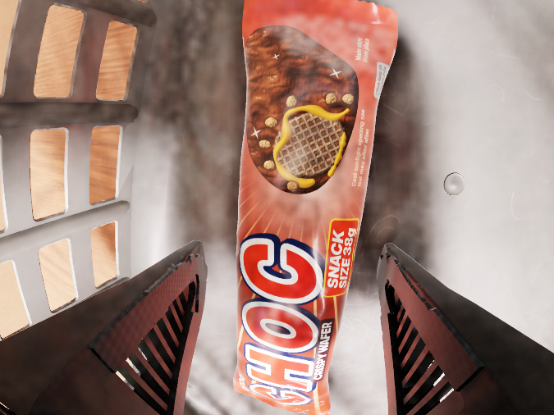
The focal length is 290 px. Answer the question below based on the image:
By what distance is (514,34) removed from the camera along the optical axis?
6.4 cm

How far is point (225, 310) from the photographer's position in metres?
0.124

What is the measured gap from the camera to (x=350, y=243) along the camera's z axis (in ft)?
0.270

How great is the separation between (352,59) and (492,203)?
0.069 meters

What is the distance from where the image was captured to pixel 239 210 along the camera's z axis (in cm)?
9.0

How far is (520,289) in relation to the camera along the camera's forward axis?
86mm

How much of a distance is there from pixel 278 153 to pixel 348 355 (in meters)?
0.091

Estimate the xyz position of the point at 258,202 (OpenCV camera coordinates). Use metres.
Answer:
(-0.005, -0.002, 0.084)

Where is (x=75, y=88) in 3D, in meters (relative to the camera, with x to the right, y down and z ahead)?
(-0.060, -0.034, 0.067)

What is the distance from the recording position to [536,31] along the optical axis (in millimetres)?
61

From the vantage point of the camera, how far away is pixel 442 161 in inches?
3.33

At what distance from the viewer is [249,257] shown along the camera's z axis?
9.0 cm

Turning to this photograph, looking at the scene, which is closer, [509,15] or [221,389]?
[509,15]

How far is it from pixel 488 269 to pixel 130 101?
0.475 feet

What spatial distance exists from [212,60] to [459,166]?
0.312 feet

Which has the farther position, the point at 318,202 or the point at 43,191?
the point at 43,191

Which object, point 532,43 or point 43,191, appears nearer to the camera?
point 532,43
